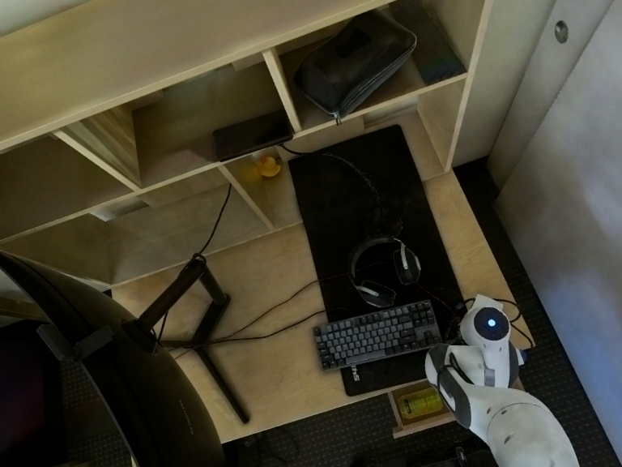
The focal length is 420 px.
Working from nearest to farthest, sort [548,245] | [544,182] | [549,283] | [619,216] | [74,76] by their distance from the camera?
1. [74,76]
2. [619,216]
3. [544,182]
4. [548,245]
5. [549,283]

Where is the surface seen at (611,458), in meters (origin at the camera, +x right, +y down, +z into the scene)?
(1.193, 0.891, 1.668)

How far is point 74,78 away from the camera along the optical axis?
0.743 meters

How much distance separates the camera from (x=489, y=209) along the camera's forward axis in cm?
206.7

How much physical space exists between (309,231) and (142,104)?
62.2 centimetres

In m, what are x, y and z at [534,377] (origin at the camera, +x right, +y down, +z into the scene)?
(0.961, 0.617, 1.806)

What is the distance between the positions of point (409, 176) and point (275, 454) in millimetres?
1386

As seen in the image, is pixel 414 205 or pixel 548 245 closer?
pixel 414 205

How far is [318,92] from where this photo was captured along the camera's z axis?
85.8cm

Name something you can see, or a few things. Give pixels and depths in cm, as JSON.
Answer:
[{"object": "yellow can", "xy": [416, 405], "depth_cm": 125.1}, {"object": "black computer monitor", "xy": [142, 417], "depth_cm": 79.0}, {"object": "black case", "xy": [330, 86], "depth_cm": 83.0}]

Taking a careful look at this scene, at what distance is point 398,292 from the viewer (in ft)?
4.174

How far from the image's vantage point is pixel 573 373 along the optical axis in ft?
5.852

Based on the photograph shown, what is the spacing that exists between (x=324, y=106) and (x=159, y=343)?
2.502 feet

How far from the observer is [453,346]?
91.5 cm

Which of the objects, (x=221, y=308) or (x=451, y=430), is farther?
(x=451, y=430)

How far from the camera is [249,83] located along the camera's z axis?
1.016 meters

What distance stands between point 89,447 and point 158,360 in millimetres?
1487

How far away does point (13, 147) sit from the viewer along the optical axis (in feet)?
3.691
